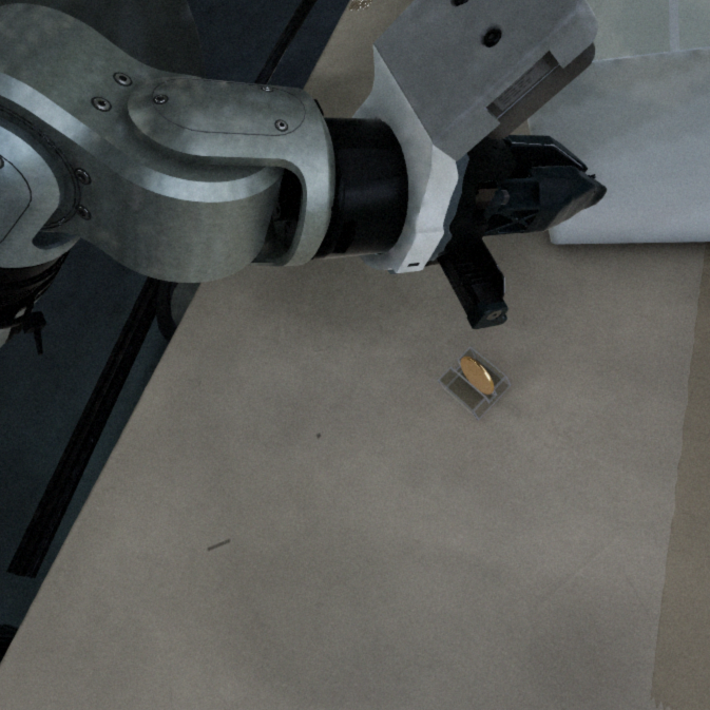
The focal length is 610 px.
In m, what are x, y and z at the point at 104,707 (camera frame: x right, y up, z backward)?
(-0.134, -0.190, -0.367)

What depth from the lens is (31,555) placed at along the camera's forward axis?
4.319 ft

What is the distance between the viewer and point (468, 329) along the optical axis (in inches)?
14.70

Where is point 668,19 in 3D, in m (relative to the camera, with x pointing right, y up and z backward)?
(0.134, 0.143, -0.236)

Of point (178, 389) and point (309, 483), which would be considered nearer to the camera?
point (309, 483)

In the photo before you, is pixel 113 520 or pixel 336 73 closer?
pixel 113 520

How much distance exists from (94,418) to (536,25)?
1415 millimetres

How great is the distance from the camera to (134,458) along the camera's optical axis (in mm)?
430

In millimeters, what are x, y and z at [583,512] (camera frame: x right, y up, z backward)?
(116, -78, -308)

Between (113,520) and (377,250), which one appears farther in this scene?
(113,520)

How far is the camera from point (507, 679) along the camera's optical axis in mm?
294

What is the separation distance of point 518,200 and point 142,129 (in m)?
0.138

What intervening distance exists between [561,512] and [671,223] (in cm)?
17.2

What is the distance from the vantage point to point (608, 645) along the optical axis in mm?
283

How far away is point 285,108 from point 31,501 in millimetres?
1579

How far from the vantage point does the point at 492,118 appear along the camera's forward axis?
0.171m

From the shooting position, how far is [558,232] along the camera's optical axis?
1.182ft

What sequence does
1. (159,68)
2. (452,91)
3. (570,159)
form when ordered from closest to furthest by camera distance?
(452,91) → (570,159) → (159,68)

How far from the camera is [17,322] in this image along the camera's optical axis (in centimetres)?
22.6

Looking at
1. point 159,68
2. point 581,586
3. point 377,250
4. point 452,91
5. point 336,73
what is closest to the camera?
point 452,91

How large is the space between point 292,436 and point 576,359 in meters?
0.178

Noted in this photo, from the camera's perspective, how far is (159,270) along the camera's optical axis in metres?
0.189

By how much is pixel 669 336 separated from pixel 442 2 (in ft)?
0.762
